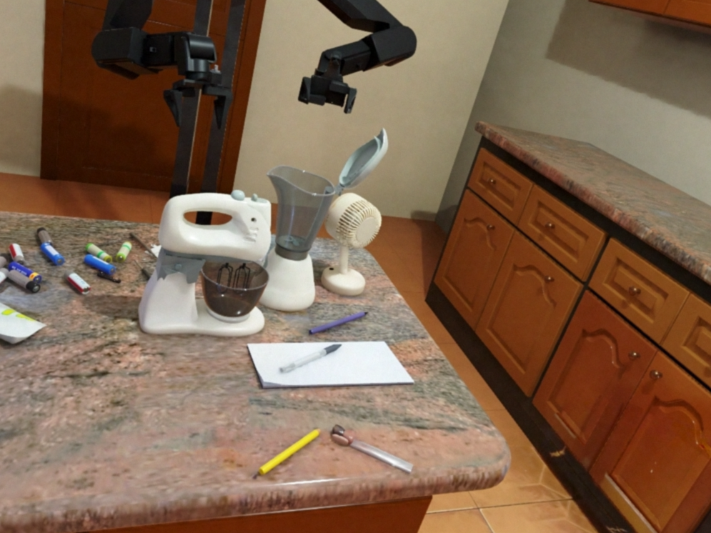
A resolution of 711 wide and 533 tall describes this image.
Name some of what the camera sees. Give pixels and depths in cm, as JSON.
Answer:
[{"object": "white stand mixer", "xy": [251, 215], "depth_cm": 81.8}, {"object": "cream desk fan", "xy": [340, 218], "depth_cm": 104.9}, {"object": "kitchen appliance", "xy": [284, 294], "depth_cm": 95.6}, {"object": "white notepad", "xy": [354, 369], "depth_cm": 86.6}, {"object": "white wavy sheet", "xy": [16, 332], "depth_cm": 74.6}]

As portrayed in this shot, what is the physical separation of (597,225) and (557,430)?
28.26 inches

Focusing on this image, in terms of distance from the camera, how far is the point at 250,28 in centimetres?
316.8

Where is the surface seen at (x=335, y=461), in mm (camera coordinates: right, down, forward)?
(-23, 225, 705)

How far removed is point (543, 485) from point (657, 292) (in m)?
0.77

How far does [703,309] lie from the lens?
64.58 inches

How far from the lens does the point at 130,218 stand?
3059 mm

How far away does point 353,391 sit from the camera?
0.83 metres

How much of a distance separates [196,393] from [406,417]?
27.2cm

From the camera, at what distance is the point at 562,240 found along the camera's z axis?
2171 mm

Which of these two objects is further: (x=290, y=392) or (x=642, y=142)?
(x=642, y=142)

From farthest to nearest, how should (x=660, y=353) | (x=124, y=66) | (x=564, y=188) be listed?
(x=564, y=188) → (x=660, y=353) → (x=124, y=66)

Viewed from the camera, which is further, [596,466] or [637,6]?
[637,6]

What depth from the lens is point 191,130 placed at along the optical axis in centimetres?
194.0

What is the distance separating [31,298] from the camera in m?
0.83

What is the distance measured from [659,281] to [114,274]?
4.949 feet

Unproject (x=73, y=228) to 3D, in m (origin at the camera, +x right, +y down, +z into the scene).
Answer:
(-0.473, -0.063, 1.030)

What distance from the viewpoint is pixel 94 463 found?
24.32 inches
